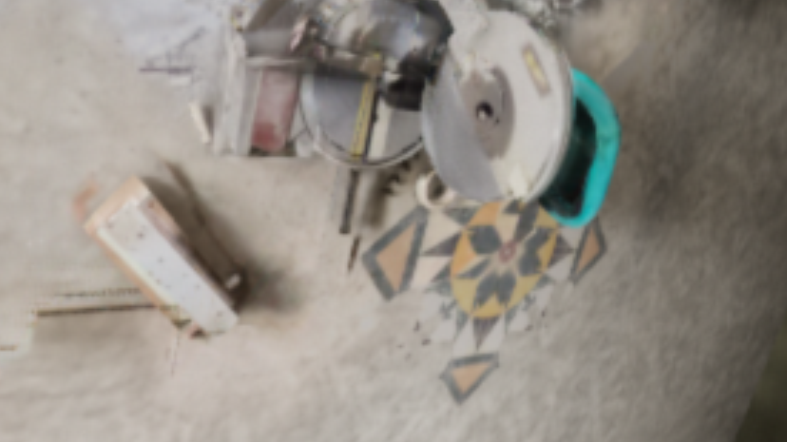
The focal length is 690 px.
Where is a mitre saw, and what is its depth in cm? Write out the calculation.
Position in the image: (366, 92)
Edges: (216, 101), (604, 91)
Apparent span = √((604 - 216)² + (101 - 91)²) = 388 px
True span ≈ 62.3 cm
Depth = focal length × true span / apparent span = 690 × 62.3 / 388 = 110.8 cm
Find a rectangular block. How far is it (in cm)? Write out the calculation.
Position in the image: (152, 238)
Edges: (107, 200), (227, 329)
Apparent span = √((227 - 107)² + (329 - 200)²) = 176 px
True span ≈ 28.7 cm
Depth = focal length × true span / apparent span = 690 × 28.7 / 176 = 112.5 cm
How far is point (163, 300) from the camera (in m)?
1.13
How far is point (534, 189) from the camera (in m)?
0.97
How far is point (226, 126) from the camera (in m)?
1.12
